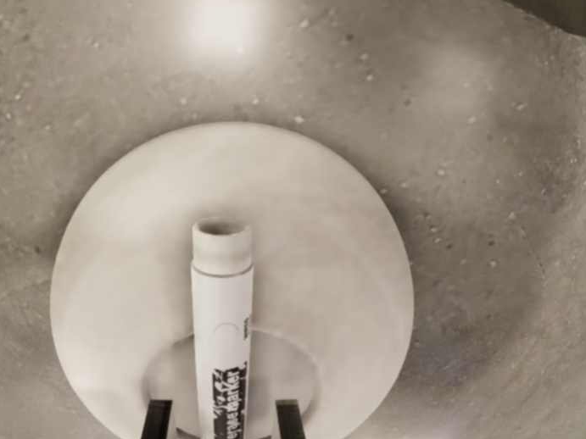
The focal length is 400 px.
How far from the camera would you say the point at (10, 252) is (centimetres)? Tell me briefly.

Close to 16.6 centimeters.

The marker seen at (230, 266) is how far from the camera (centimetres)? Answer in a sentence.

It's about 9.3 centimeters away.

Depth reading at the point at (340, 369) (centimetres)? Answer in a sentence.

It's about 13.1 centimeters away.

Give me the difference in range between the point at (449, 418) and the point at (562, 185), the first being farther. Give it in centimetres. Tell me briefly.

Approximately 5.1 centimeters.

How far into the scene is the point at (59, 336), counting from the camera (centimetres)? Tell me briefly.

Close to 12.5 centimeters.

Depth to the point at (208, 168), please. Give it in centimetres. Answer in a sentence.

Its depth is about 12.4 centimeters.

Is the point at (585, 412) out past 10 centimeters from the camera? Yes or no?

Yes.

